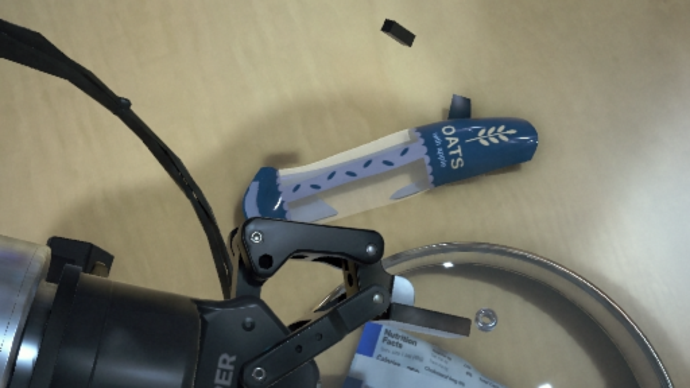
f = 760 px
Q: At what distance from the camera does point (99,317) appear (inches)?
A: 9.8 inches
Q: What's the z-distance of point (418,214) from the camera (inches)?
A: 17.0 inches
Q: Looking at this photo, what's the depth of point (578,147) (inches)?
A: 17.2 inches
Q: Distance of point (107,72) relative to point (418,214) (inches)?
A: 8.2 inches
Q: Depth to point (107,72), please. I need it in inches.
A: 18.2 inches
Q: What's the distance to point (130,187) from the camera position (inches)?
A: 17.4 inches
Q: Please report the distance between the lens and point (142,42). I need it in inches.
A: 18.4 inches
Q: camera to point (388,112) distance pls
I need it in inches.
A: 17.7 inches
